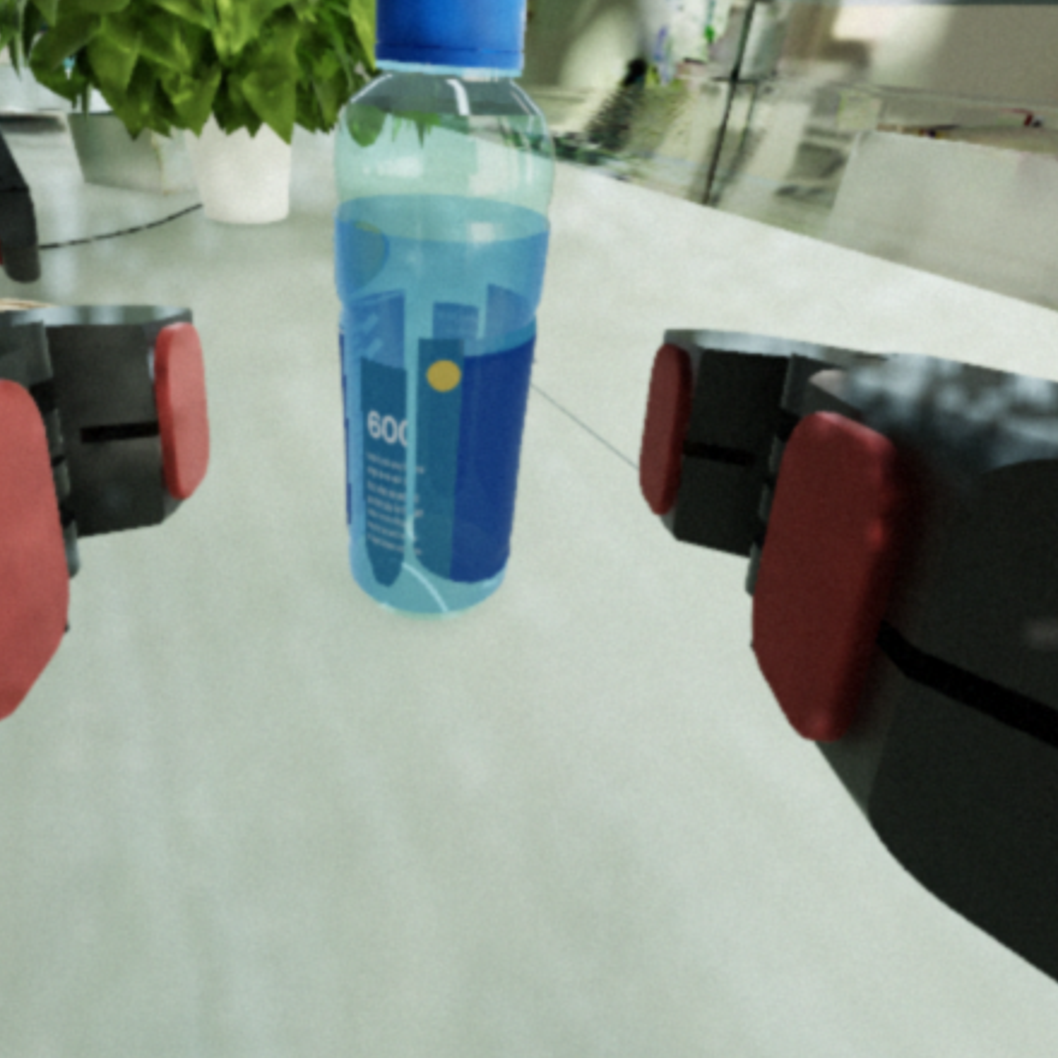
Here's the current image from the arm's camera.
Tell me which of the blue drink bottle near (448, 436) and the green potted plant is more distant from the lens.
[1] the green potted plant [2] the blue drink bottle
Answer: 1
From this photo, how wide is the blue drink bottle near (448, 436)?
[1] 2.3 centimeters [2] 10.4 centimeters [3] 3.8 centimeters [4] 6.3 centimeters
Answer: 4
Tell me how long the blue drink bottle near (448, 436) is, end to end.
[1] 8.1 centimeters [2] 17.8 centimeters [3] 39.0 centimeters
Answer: 2
